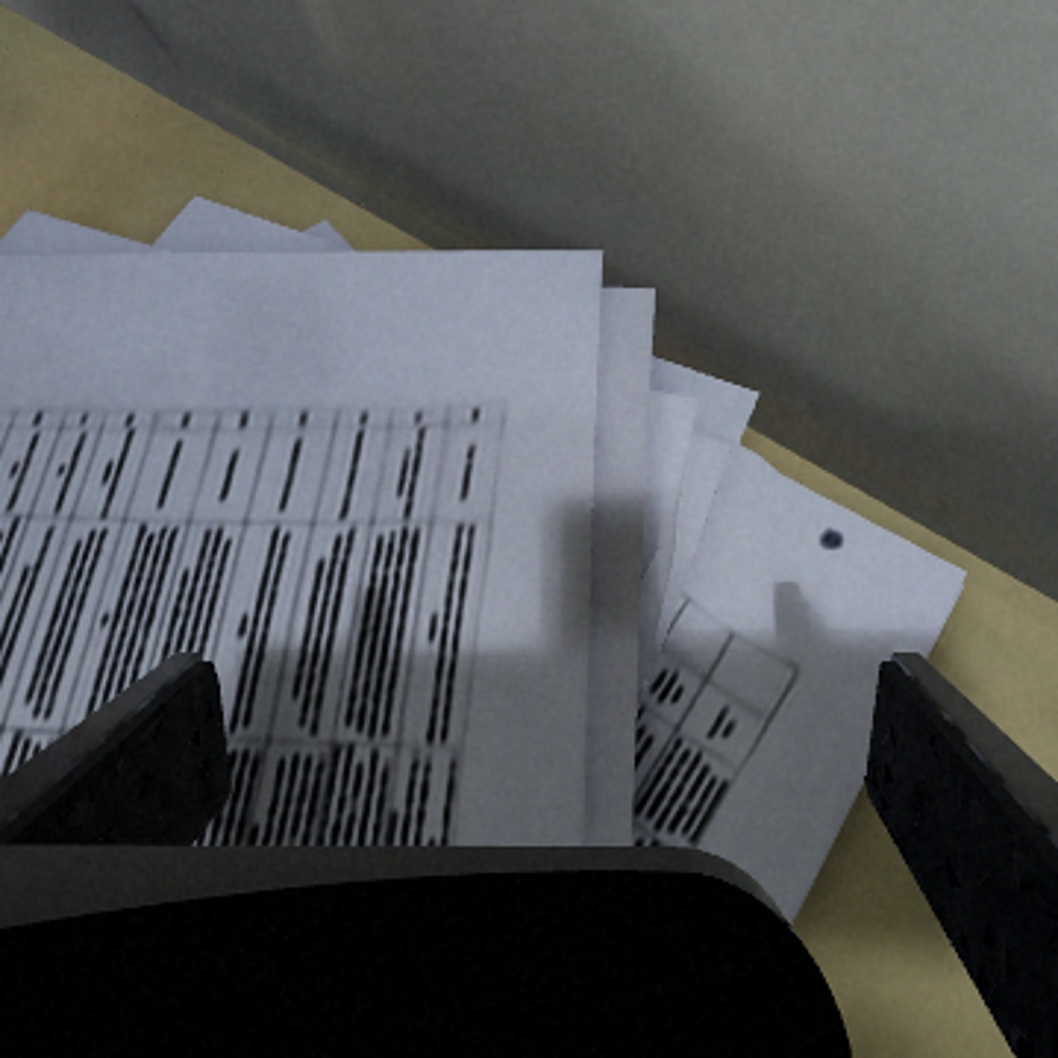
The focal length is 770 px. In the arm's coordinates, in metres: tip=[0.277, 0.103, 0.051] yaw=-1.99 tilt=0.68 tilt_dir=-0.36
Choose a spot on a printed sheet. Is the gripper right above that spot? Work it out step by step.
Printed sheet: pixel (624, 412)
Spot straight below the gripper: (578, 775)
Offset right in the image ≈ 0.012 m
Offset up in the image ≈ 0.097 m
Image right, in the arm's axes = (cos(yaw), sin(yaw)) = (cos(-1.99), sin(-1.99)) = (-0.407, -0.913)
Image up, in the arm's axes = (-sin(yaw), cos(yaw)) = (0.913, -0.407)
Move = offset right × image right + offset up × image up = 0.012 × (-0.407, -0.913) + 0.097 × (0.913, -0.407) = (0.084, -0.050) m
Goal = tip + move = (0.277, 0.103) + (0.084, -0.050) = (0.361, 0.053) m
Length of the move = √(0.084² + (-0.050)²) = 0.098 m
Lined up (within 0.02 m)? 0.098 ≥ 0.02, so no
